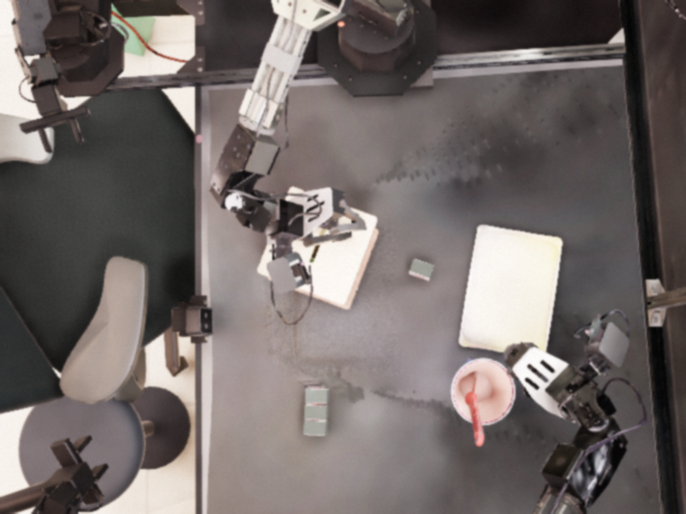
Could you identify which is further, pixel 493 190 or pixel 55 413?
pixel 55 413

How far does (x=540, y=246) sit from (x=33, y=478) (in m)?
1.129

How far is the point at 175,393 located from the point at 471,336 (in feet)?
3.500

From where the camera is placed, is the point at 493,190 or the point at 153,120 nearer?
the point at 493,190

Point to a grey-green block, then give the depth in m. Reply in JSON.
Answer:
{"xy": [315, 409], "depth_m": 1.195}

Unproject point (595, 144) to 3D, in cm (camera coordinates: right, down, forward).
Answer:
(42.8, -19.2, 125.6)

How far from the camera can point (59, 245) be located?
153.3 centimetres

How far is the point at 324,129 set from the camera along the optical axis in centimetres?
129.7

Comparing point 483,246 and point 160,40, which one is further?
point 160,40

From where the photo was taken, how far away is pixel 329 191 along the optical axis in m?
1.002

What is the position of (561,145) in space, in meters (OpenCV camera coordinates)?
(0.371, -0.190, 1.260)

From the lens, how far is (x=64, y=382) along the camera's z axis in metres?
1.356

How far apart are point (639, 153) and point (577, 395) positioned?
1.667 ft

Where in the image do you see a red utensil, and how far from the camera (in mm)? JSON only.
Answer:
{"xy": [470, 401], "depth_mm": 1125}

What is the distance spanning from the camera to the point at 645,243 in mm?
1208

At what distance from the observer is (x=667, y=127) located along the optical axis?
1141mm

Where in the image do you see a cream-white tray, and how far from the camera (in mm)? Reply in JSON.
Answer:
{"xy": [509, 284], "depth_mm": 1231}

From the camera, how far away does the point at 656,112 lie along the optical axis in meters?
1.185

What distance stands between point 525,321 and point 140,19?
1.368 m

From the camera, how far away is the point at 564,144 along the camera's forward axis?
1260 millimetres
